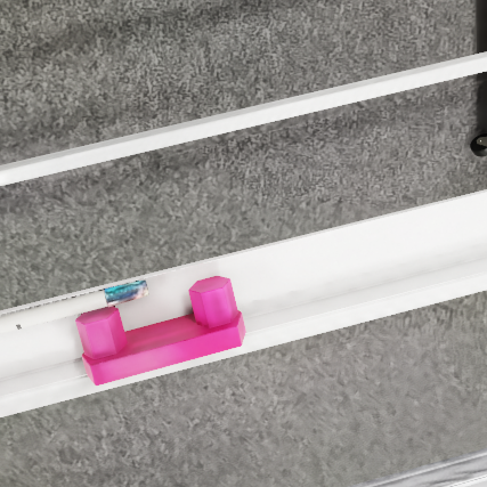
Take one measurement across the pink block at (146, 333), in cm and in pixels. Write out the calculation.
Physical size ≈ 13.7 cm
Opposite edges: (83, 351), (237, 308)
Apparent size = √((237 − 83)² + (351 − 308)²) = 160 px
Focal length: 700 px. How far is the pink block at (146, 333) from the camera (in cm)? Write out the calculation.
Distance = focal length × physical size ÷ apparent size = 700 × 13.7 ÷ 160 = 59.9 cm
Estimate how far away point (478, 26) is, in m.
1.304
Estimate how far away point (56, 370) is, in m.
0.633
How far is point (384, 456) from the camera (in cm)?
177.8
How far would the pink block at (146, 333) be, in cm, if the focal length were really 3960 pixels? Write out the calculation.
Distance = focal length × physical size ÷ apparent size = 3960 × 13.7 ÷ 160 = 339.1 cm
